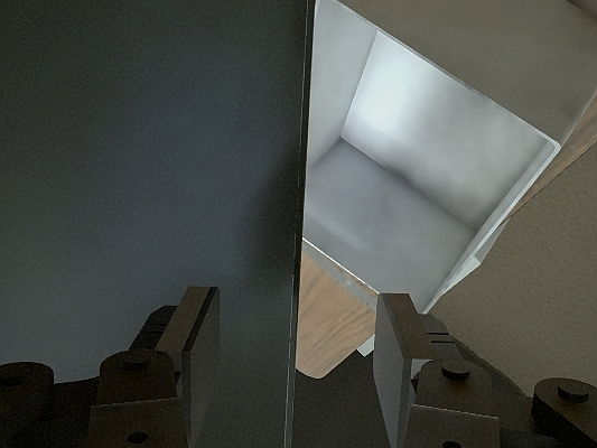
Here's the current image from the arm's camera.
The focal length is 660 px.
**Question:** Next: the spot at [520, 406] or the spot at [456, 113], which is closer to the camera?
a. the spot at [520, 406]
b. the spot at [456, 113]
**Answer:** a

**Question:** Which lies at a shorter distance from the camera: the spot at [528, 225] or the spot at [212, 246]?
a. the spot at [212, 246]
b. the spot at [528, 225]
**Answer:** a

**Question:** what is the distance from camera to the spot at [519, 40] minus the distance to the spot at [25, 168]
a. 9.7 cm
b. 6.1 cm
c. 15.2 cm
d. 3.9 cm
**Answer:** a

**Question:** How far do you reckon the spot at [528, 225] is from the spot at [519, 40]?
a. 47.4 cm
b. 82.0 cm
c. 141.8 cm
**Answer:** c

**Question:** Tell me how far into the scene the spot at [61, 255] sits, measured from the camera.
a. 29.2 cm
b. 9.9 cm
c. 5.8 cm
d. 17.0 cm
**Answer:** d

**Question:** How far off is the spot at [61, 255] from the spot at [520, 406]?
a. 16.6 cm
b. 11.6 cm
**Answer:** b

